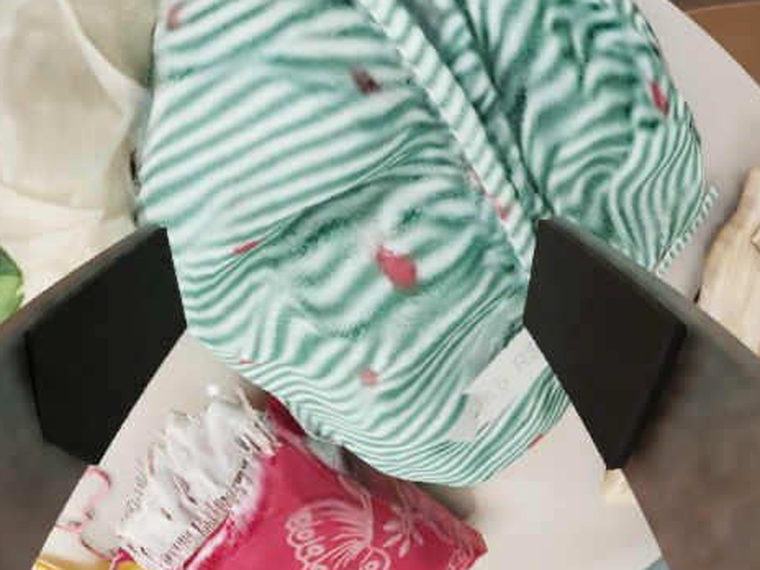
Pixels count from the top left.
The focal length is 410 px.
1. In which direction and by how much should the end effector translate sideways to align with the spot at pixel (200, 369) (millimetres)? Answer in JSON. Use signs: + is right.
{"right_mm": -87}
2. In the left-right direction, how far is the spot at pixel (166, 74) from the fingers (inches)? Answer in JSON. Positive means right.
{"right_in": -2.0}
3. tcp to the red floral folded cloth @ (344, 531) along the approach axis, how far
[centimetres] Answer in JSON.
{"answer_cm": 2.8}
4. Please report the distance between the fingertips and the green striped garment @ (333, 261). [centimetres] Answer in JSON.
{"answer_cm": 2.8}
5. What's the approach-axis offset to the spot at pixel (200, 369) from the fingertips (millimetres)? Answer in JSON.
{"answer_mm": 87}
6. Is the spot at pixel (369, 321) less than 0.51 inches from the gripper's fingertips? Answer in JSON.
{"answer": false}
